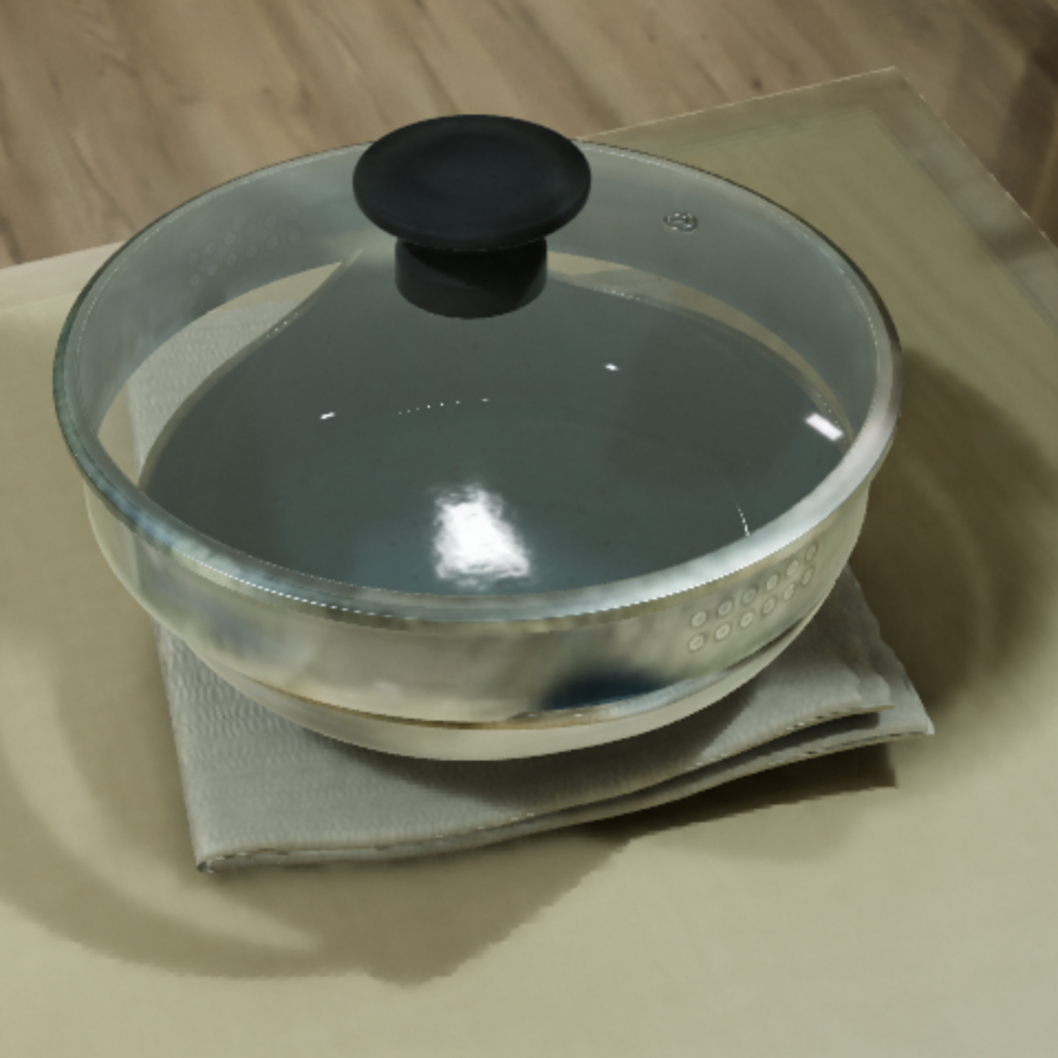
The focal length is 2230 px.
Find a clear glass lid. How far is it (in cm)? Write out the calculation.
Location: (307, 448)
Edges: (84, 493), (898, 335)
Span in pixels = sqrt((898 - 84)^2 + (493 - 335)^2) = 829 px
Actual span ≈ 19.8 cm
Depth = focal length * actual span / span in pixels = 2230 * 19.8 / 829 = 53.3 cm
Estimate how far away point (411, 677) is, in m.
0.49
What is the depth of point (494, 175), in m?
0.51
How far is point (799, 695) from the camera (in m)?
0.55
